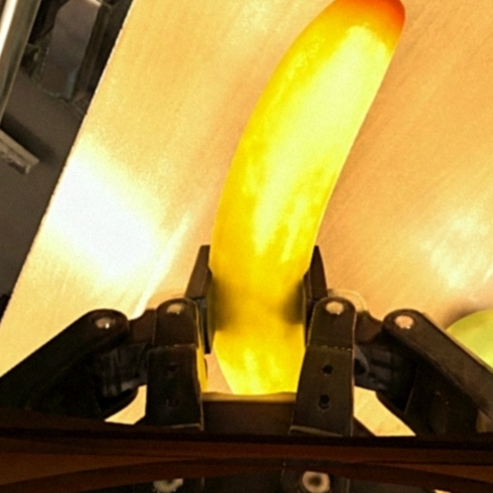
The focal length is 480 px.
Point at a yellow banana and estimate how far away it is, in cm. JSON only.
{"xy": [351, 42], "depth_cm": 12.6}
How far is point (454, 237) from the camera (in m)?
0.215
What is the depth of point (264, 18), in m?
0.175
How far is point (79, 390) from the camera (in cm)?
11.8
